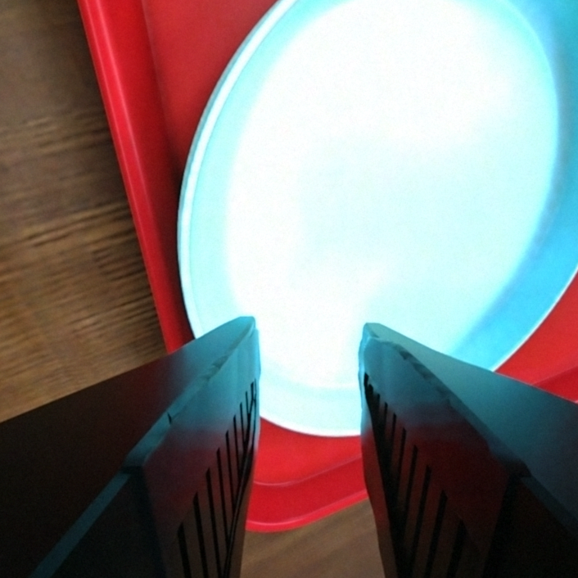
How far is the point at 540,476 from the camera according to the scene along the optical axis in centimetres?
3.0

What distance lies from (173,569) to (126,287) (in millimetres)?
129

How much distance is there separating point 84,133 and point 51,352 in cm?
7.6

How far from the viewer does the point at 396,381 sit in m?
0.062

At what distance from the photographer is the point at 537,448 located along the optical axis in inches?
1.35

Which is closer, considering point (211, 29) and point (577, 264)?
point (211, 29)

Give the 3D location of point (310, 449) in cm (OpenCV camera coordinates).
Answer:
(1.1, 8.1, 22.8)

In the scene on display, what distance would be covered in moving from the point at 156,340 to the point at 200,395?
0.132 meters

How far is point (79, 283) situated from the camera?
0.153 meters

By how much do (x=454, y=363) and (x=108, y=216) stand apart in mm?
125

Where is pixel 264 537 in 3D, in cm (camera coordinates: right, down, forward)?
(-1.4, 13.6, 24.9)

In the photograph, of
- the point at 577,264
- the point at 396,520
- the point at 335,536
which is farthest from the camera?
the point at 335,536

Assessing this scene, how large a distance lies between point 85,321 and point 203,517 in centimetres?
12.4

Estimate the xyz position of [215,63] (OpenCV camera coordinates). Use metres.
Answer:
(-0.022, -0.069, 0.137)

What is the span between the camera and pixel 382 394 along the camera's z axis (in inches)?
2.76

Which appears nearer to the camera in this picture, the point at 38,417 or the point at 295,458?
the point at 38,417

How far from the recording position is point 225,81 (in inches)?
4.23

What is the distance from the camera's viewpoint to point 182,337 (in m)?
0.155

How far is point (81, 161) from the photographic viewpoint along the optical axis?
13.8 centimetres

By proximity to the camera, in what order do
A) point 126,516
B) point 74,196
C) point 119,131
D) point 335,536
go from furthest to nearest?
point 335,536
point 74,196
point 119,131
point 126,516

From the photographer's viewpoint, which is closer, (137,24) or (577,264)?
(137,24)

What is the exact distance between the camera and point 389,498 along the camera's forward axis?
7.0 centimetres

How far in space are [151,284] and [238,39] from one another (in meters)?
0.080
